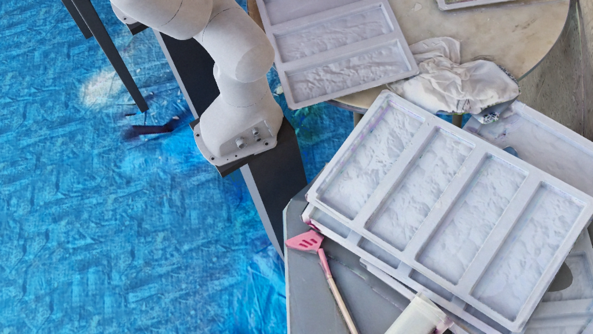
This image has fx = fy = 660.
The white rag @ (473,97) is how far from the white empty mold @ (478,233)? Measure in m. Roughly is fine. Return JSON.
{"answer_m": 0.3}
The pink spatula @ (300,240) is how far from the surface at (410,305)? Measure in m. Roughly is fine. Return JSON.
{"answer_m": 0.3}
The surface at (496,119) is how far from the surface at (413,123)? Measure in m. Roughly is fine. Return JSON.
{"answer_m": 0.2}
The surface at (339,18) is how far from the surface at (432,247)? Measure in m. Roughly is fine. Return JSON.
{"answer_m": 0.7}
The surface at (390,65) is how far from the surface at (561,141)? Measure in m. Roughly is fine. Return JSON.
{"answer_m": 0.4}
